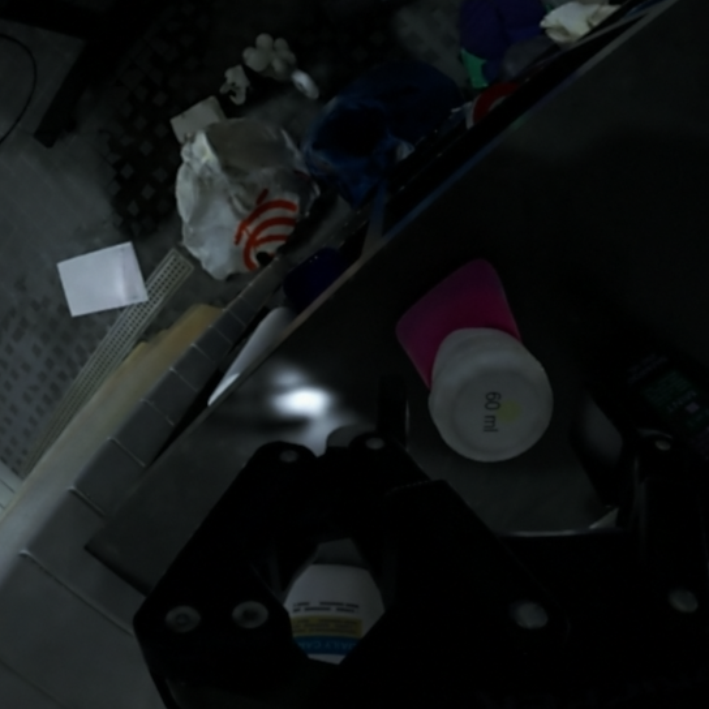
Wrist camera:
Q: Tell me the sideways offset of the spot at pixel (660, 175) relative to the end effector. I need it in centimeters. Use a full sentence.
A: In the left-right direction, the spot at pixel (660, 175) is displaced from the claw by 10.2 centimeters right.
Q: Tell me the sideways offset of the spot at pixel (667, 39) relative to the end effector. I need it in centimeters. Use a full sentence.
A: In the left-right direction, the spot at pixel (667, 39) is displaced from the claw by 10.4 centimeters right.
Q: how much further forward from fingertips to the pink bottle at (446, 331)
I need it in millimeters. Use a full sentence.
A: The approach depth from the fingertips to the pink bottle at (446, 331) is about 38 millimeters.
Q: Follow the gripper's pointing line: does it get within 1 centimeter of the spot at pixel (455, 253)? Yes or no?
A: no
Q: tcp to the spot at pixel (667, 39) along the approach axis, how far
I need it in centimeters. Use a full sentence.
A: Moving straight along its axis, the tool tip reaches the level of the spot at pixel (667, 39) after 10.3 centimeters.
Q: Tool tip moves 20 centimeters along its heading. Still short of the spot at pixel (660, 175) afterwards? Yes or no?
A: no
